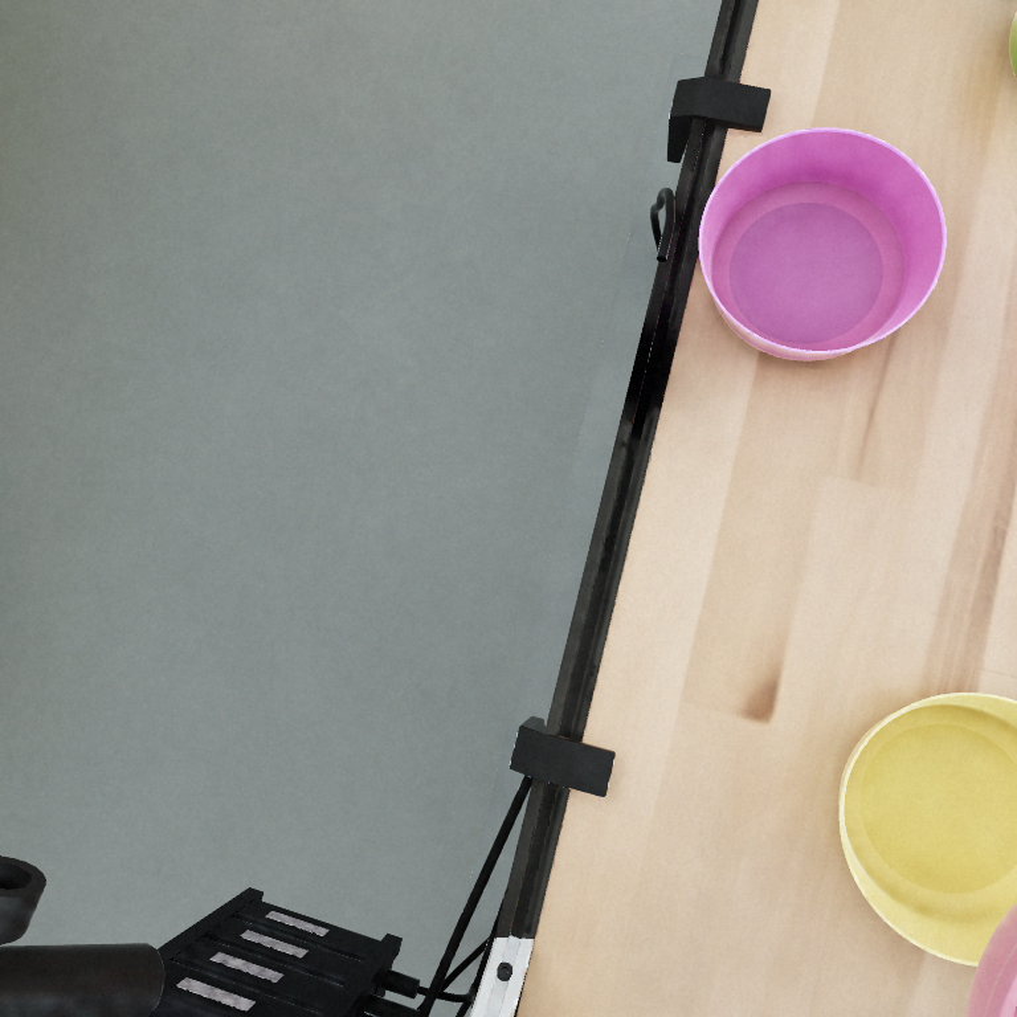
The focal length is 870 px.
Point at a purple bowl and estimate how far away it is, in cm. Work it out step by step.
Location: (853, 260)
Opposite edges: (780, 135), (864, 345)
Size in the image = √((864 - 780)² + (345 - 135)²) = 226 px
Physical size ≈ 11.6 cm
Depth = focal length · physical size / size in the image = 870 · 11.6 / 226 = 44.7 cm
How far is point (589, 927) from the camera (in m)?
0.45
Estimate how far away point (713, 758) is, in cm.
45.3
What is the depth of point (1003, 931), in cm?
25.2
